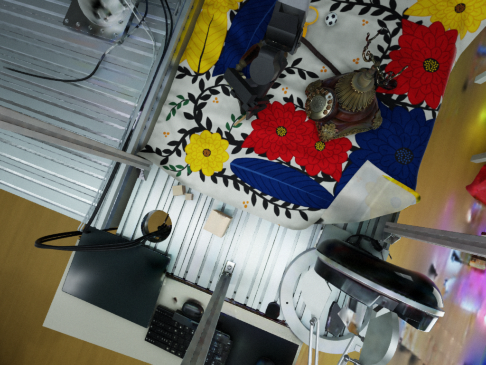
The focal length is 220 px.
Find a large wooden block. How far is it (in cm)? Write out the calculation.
Location: (219, 223)
Edge pixels: (212, 233), (223, 212)
Span in pixels = √((223 - 212)² + (233 - 212)²) = 24 px
True span ≈ 6.9 cm
Depth = focal length · true span / span in pixels = 220 · 6.9 / 24 = 63.2 cm
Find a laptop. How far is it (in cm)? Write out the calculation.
Location: (137, 287)
Edge pixels: (72, 260), (159, 292)
Span in pixels = √((159 - 72)² + (292 - 260)²) = 93 px
True span ≈ 29.7 cm
Depth = focal length · true span / span in pixels = 220 · 29.7 / 93 = 70.3 cm
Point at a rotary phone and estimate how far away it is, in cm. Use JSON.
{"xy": [328, 101], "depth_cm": 57.7}
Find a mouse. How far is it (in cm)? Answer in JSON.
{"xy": [199, 312], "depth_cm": 63.2}
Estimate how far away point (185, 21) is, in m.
0.680
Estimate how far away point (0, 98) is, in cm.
70.9
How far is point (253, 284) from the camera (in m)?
0.656
